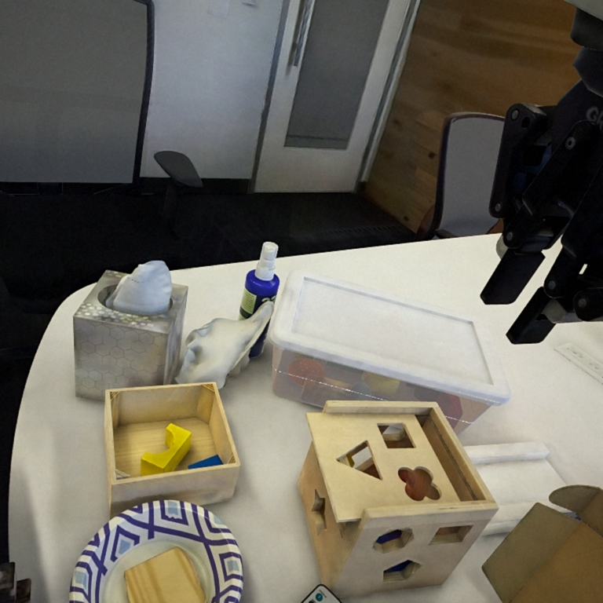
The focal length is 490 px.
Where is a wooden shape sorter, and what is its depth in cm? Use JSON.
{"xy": [445, 505], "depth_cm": 45.6}
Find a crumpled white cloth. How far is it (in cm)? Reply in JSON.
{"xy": [226, 337], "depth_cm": 70.1}
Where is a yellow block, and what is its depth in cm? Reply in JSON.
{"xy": [179, 438], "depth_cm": 58.0}
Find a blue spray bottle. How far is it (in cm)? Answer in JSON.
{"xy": [259, 293], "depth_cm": 71.4}
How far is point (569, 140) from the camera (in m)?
0.217
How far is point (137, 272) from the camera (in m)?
0.558
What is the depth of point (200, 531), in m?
0.503
